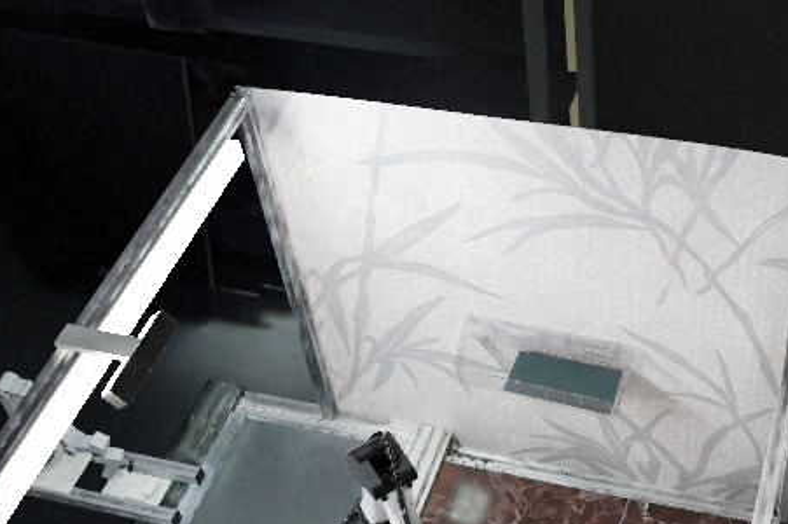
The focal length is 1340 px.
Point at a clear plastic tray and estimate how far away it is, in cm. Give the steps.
Pixel: (493, 358)
Endpoints: (457, 346), (625, 385)
Span in the image = sqrt((625 - 457)**2 + (385 - 346)**2) = 172 px
Real span ~ 34.6 cm
Distance = focal length * real span / span in the image = 1340 * 34.6 / 172 = 269.6 cm
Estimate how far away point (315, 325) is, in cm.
285.5
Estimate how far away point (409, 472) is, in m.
2.436
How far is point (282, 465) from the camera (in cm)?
298.9
